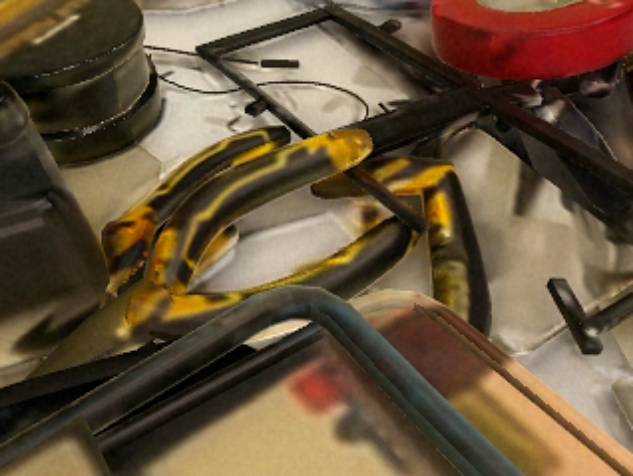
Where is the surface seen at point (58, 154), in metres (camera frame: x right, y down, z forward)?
(-0.091, -0.030, 0.240)

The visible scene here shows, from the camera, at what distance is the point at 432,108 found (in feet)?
0.813

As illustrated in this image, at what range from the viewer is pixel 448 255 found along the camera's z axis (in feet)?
0.662

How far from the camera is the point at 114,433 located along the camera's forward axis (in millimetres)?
100

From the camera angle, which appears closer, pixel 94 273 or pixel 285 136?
pixel 94 273

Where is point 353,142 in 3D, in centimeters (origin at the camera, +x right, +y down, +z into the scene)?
(1.0, -2.8, 21.7)

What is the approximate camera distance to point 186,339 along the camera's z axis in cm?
11.1

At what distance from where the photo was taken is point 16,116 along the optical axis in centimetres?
17.0

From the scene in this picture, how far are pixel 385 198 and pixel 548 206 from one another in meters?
0.049

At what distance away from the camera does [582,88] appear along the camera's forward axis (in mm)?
269

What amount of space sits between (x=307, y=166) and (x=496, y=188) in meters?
0.059

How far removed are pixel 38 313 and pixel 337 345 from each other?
9.3cm

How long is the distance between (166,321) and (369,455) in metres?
0.090

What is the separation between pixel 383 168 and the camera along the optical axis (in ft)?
0.744

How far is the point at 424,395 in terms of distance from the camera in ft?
0.333
